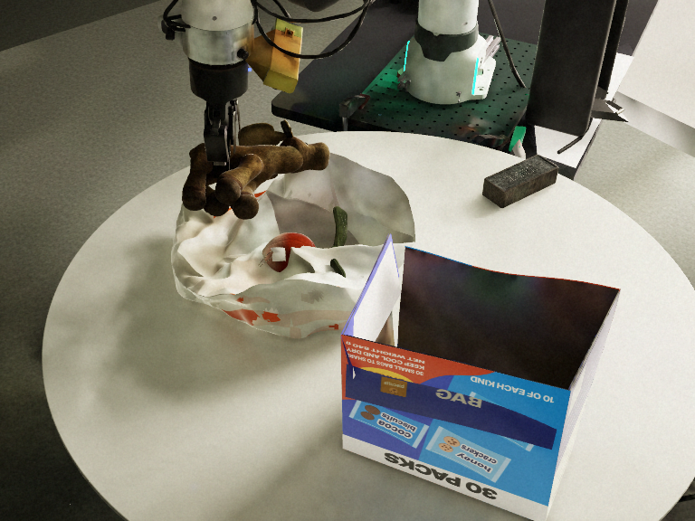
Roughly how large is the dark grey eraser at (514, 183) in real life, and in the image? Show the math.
Physical size ≈ 13.4 cm
Edges: (485, 197), (556, 164)
Size in the image = √((556 − 485)² + (197 − 164)²) = 78 px
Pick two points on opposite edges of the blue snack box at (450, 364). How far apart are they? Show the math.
Physical size ≈ 26.4 cm
Edges: (342, 331), (584, 407)
Size in the image = √((584 − 342)² + (407 − 331)²) = 254 px
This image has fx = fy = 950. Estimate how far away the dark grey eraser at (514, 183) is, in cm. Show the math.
Depth = focal length × physical size / size in the image = 950 × 13.4 / 78 = 163.2 cm
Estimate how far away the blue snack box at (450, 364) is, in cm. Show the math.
Depth = focal length × physical size / size in the image = 950 × 26.4 / 254 = 98.7 cm
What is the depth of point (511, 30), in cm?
212.0
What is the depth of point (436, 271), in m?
1.076
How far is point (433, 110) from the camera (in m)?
1.820
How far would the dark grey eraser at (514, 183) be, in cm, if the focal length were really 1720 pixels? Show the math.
Depth = focal length × physical size / size in the image = 1720 × 13.4 / 78 = 295.5 cm
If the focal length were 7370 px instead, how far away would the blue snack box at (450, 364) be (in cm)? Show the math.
Depth = focal length × physical size / size in the image = 7370 × 26.4 / 254 = 766.0 cm
